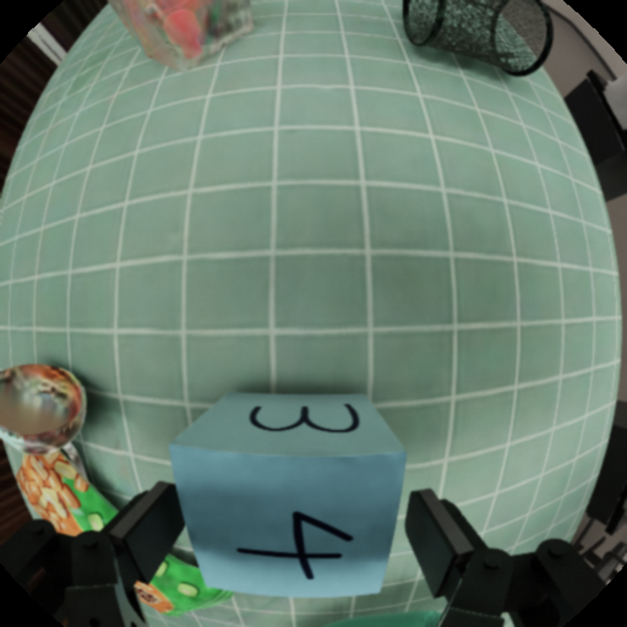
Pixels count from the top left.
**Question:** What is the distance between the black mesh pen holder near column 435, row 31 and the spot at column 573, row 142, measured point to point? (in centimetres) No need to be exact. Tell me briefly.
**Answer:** Around 17 centimeters.

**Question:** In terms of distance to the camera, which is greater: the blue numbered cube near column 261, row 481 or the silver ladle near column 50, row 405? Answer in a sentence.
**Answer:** The silver ladle is the more distant one.

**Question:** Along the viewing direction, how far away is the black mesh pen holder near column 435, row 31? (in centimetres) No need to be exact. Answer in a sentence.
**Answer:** The camera is 10 centimeters from the black mesh pen holder near column 435, row 31.

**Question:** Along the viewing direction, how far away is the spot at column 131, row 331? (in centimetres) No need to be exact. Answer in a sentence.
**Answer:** The spot at column 131, row 331 sits about 13 centimeters away.

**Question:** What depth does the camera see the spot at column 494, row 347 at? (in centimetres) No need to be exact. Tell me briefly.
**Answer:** 13 centimeters from the camera.

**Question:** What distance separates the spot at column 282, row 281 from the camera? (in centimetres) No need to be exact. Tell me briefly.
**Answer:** Roughly 13 centimeters from the viewpoint.

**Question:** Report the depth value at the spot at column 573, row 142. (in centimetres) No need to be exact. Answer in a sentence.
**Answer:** The camera is 14 centimeters from the spot at column 573, row 142.

